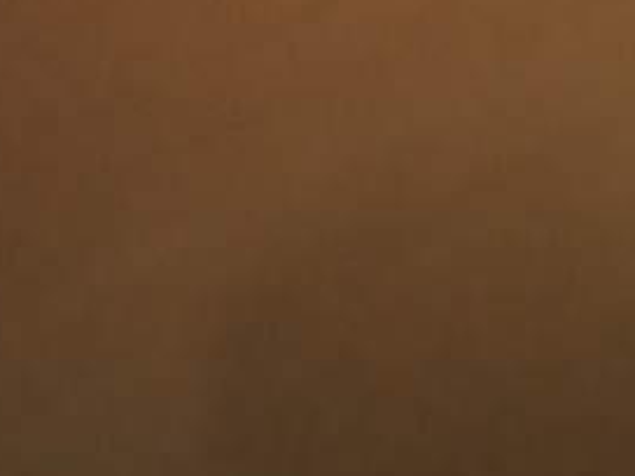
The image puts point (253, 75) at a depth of 0.275 meters.
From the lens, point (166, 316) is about 0.270 meters away.
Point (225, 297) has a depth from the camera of 0.270 meters.
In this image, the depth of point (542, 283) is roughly 0.272 meters.
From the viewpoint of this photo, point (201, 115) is 0.274 meters away.
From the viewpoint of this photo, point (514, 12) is 0.278 meters away.
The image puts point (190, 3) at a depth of 0.276 meters.
